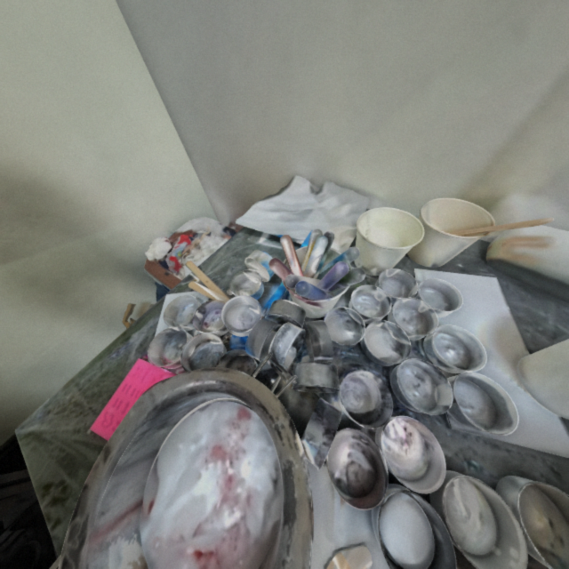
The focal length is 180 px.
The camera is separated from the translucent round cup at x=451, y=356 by 7.0 inches.
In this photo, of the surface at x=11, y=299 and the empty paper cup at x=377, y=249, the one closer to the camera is the empty paper cup at x=377, y=249.
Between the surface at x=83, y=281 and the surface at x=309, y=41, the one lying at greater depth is the surface at x=83, y=281.
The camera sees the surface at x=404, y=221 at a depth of 8.7 inches.
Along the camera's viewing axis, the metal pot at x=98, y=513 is 4.3 inches out.
